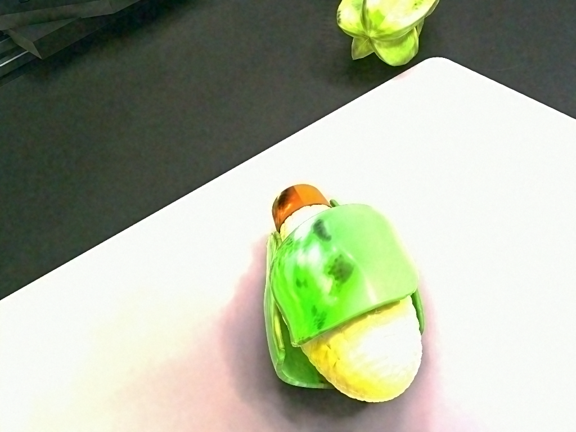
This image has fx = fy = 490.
Q: Nearer to camera: the toy corn seen at (x=333, y=262), or the spot at (x=231, y=175)?
A: the toy corn seen at (x=333, y=262)
Q: Measure how far the spot at (x=231, y=175) and the toy corn seen at (x=333, y=262) are from each other.
A: 106 mm
Q: Could you tell me how far apart the spot at (x=363, y=262) and the spot at (x=484, y=25) really are?
A: 220 mm
Q: how far is the spot at (x=458, y=70) from the spot at (x=450, y=247) in real life
A: 111 mm
